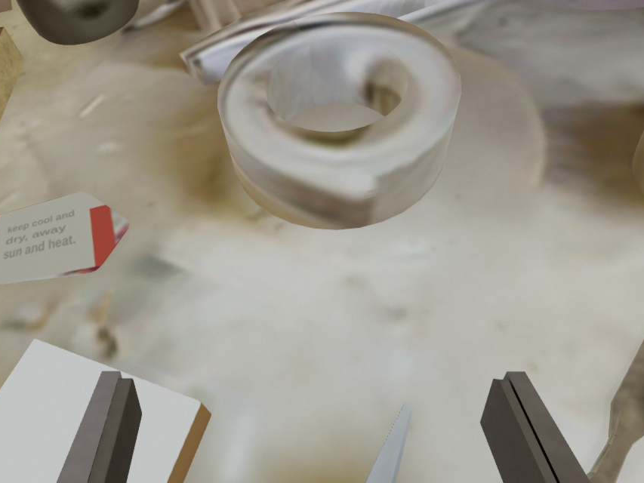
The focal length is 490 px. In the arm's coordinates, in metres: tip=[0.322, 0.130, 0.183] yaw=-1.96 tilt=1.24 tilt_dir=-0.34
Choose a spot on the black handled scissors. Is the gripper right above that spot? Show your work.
Black handled scissors: pixel (387, 452)
Where the gripper would land: (325, 465)
Gap right in the picture: about 0.024 m
Gap up in the picture: about 0.003 m
Picture right, in the arm's axes = (cos(yaw), sin(yaw)) = (cos(-1.96), sin(-1.96)) = (-0.379, -0.925)
Picture up, in the arm's axes = (-sin(yaw), cos(yaw)) = (0.925, -0.379)
Move = gap right * picture right + gap up * picture up = 0.024 * (-0.379, -0.925) + 0.003 * (0.925, -0.379) = (-0.006, -0.023) m
Target = tip + move = (0.322, 0.130) + (-0.006, -0.023) = (0.316, 0.107) m
Length of the move = sqrt((-0.006)^2 + (-0.023)^2) = 0.024 m
Lined up (within 0.02 m)? 0.024 >= 0.02, so no
